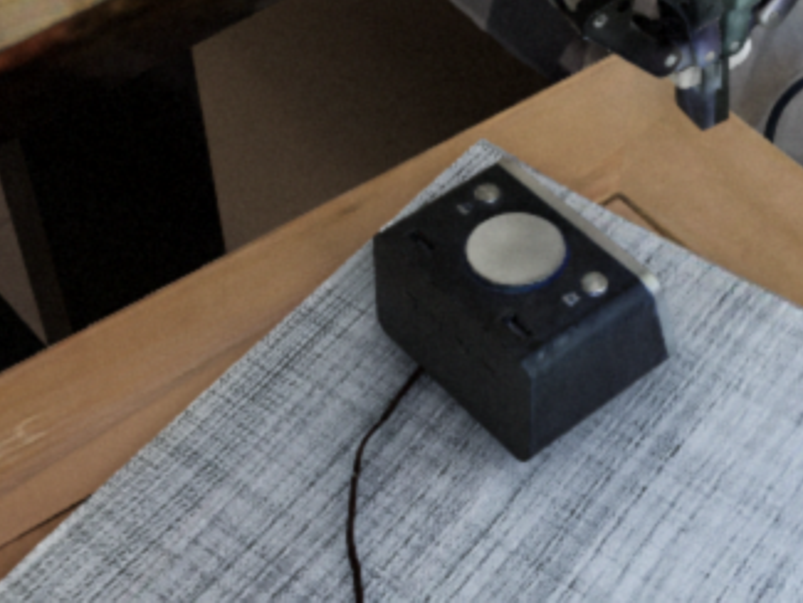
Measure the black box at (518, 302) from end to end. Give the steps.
Real size ≈ 11.1 cm
Endpoints: (418, 207), (617, 397)
Size in the image = √((617 − 418)² + (397 − 207)²) = 275 px
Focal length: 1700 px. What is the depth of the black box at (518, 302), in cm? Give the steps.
Depth = focal length × real size / size in the image = 1700 × 11.1 / 275 = 68.6 cm
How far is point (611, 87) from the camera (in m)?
0.849
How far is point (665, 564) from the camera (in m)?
0.646
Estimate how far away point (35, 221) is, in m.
0.878
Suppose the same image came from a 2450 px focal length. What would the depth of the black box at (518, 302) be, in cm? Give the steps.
Depth = focal length × real size / size in the image = 2450 × 11.1 / 275 = 98.9 cm
